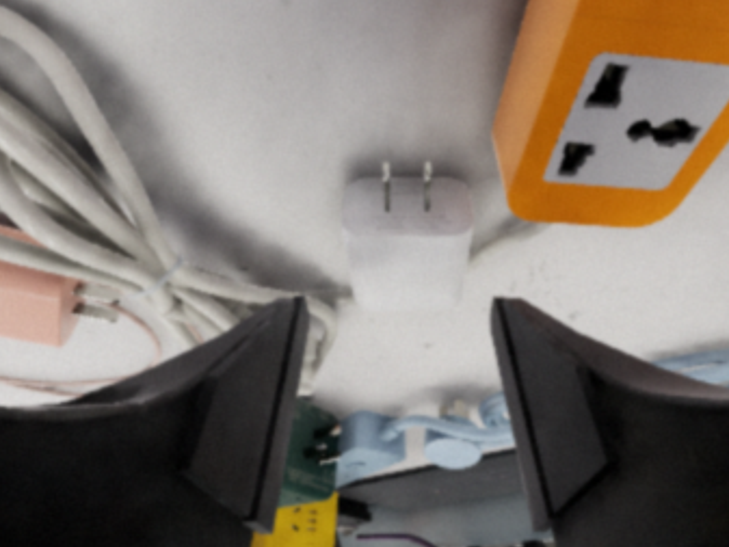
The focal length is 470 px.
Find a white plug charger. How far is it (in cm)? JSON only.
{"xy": [396, 267], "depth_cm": 15.7}
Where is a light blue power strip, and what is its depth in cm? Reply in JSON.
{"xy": [375, 446], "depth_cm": 31.6}
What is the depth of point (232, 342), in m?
0.102
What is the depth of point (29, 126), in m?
0.137
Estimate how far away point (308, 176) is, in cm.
16.1
